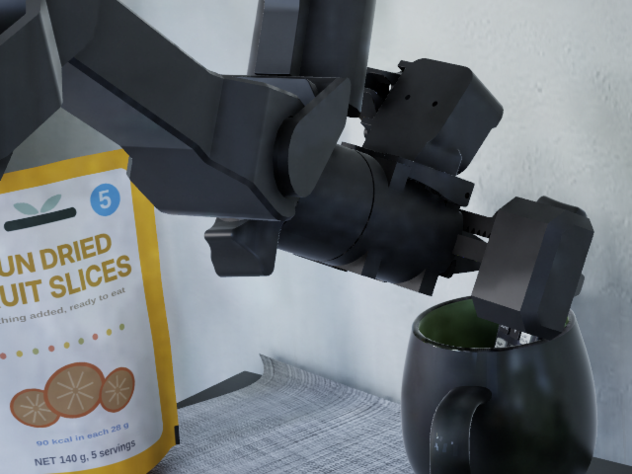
camera to the spot at (45,343) distance pls
=> Approx. 116.8 cm
If you measured from the camera, how much farther would the spot at (275,400) be than the spot at (422,185)?
=> Approx. 30.6 cm
Estimate the distance from the camera to the spot at (406,442).
=> Approx. 111.5 cm
